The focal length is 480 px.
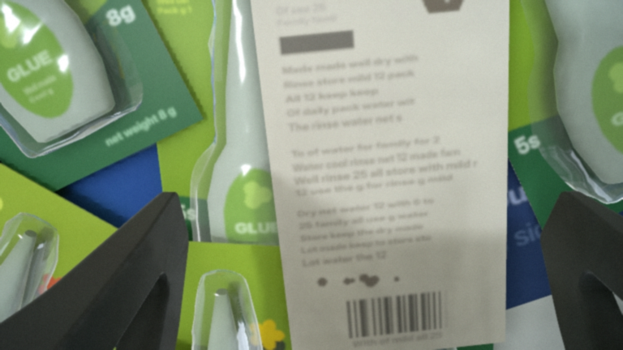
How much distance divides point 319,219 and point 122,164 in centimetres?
6.4

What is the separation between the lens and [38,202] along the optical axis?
0.141 metres

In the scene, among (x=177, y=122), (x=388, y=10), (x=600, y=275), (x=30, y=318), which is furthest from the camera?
(x=177, y=122)

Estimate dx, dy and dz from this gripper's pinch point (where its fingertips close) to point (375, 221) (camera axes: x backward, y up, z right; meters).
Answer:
(-0.031, -0.005, 0.006)

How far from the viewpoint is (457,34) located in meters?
0.114

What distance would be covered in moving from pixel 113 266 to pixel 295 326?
7.7 cm

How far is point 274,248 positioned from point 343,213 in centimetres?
2.1

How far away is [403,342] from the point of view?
0.444ft

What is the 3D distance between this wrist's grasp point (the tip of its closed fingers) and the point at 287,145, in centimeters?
3.3

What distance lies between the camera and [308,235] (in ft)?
0.413

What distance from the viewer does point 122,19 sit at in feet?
0.424

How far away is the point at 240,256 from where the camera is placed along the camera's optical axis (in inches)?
5.16

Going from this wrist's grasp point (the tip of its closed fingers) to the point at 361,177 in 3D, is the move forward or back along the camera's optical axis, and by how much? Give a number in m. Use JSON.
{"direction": "forward", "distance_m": 0.028}

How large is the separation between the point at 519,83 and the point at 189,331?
118 mm

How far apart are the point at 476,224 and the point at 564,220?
0.038m

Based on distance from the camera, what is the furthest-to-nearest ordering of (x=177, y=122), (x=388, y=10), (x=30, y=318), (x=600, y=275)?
(x=177, y=122), (x=388, y=10), (x=600, y=275), (x=30, y=318)

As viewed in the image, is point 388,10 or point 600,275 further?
point 388,10

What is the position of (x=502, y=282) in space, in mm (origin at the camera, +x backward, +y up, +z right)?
(-132, -30, 52)

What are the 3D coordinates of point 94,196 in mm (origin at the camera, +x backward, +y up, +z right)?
(-147, -7, -67)

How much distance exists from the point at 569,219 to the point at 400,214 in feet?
0.148

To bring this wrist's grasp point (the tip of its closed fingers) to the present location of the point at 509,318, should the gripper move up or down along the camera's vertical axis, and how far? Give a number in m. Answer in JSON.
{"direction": "down", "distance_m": 0.038}

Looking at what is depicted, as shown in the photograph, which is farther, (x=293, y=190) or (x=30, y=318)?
(x=293, y=190)

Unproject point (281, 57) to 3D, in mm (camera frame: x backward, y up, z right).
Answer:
(-114, 28, -7)

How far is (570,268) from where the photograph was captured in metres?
0.087

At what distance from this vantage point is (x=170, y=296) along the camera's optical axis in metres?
0.085

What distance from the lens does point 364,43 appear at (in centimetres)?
11.4

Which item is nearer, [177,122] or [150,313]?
[150,313]
